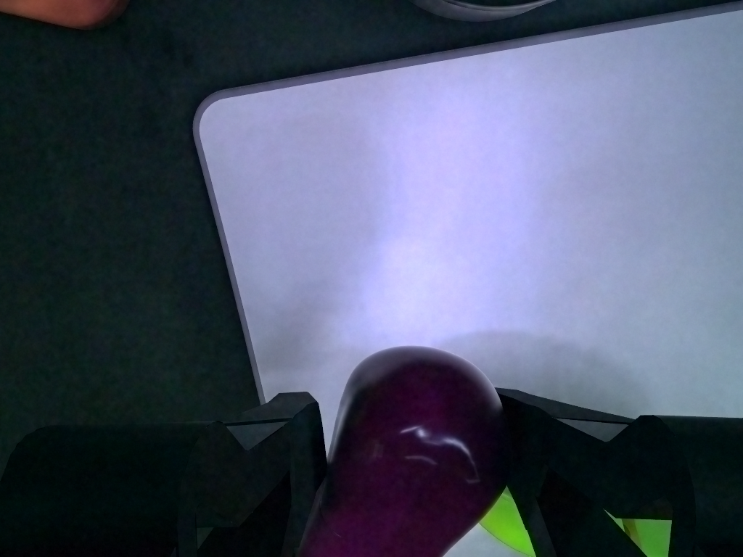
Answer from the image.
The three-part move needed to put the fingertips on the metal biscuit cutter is 13 millimetres right, 100 millimetres up and 30 millimetres forward.
